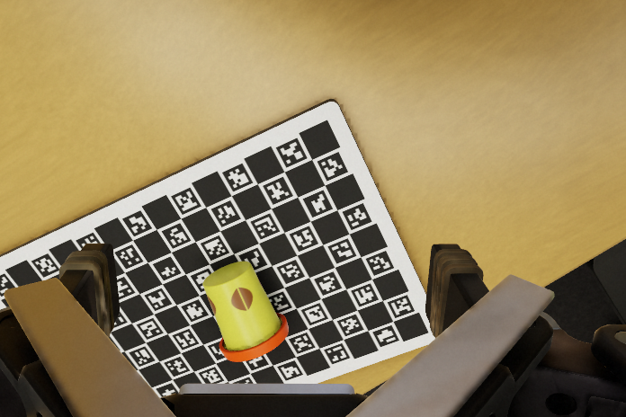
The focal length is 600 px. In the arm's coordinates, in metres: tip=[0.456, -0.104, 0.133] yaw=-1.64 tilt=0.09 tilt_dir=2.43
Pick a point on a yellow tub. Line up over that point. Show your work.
Yellow tub: pixel (246, 320)
Where the gripper would land: (295, 82)
Gap right in the image ≈ -0.029 m
Gap up in the image ≈ -0.149 m
Image right, in the arm's axes = (cos(yaw), sin(yaw)) = (cos(-1.64), sin(-1.64)) = (-0.069, -0.998)
Image up, in the arm's axes = (-sin(yaw), cos(yaw)) = (0.998, -0.069)
Move = gap right × image right + gap up × image up = -0.029 × (-0.069, -0.998) + (-0.149) × (0.998, -0.069) = (-0.147, 0.039) m
New position = tip + move = (0.456, -0.104) + (-0.147, 0.039) = (0.309, -0.065) m
Distance to move = √((-0.147)² + 0.039²) = 0.152 m
Already lined up (within 0.02 m)? 0.152 ≥ 0.02, so no
